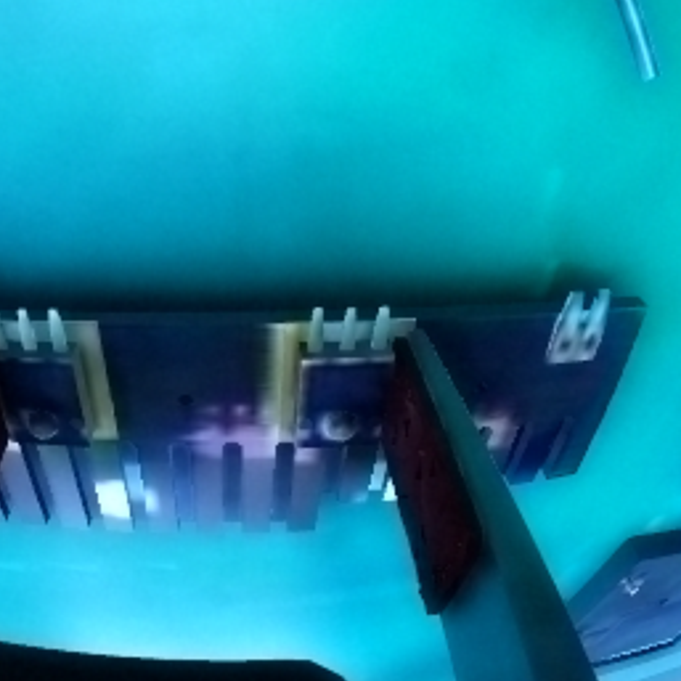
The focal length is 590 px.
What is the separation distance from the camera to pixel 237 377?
0.10 metres

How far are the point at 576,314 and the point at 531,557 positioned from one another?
56 millimetres

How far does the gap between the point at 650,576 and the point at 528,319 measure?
0.520ft

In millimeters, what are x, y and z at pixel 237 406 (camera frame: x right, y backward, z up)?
(-19, -107, -12)

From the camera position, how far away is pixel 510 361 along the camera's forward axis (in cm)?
11.2

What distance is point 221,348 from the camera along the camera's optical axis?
99 mm

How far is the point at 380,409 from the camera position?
10.5 centimetres

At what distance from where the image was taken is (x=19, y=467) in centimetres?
11.0

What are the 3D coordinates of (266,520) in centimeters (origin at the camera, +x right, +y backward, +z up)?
(-1.6, -12.9, -4.1)

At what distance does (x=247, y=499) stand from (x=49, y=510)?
48 millimetres

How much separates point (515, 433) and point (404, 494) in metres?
0.04

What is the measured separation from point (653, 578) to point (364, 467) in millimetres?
159

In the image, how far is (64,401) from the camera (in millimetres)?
94

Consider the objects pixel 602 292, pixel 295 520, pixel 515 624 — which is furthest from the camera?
pixel 295 520

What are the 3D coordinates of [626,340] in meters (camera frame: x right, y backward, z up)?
(0.061, -0.116, -0.002)

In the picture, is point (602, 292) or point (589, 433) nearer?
point (602, 292)

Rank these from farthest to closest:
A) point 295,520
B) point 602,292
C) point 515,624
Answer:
point 295,520, point 602,292, point 515,624

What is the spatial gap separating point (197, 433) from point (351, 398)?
0.101 feet

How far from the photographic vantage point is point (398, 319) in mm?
101

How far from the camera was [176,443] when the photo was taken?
0.378 feet

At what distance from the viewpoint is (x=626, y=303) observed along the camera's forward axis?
0.11 m

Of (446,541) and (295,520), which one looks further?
(295,520)
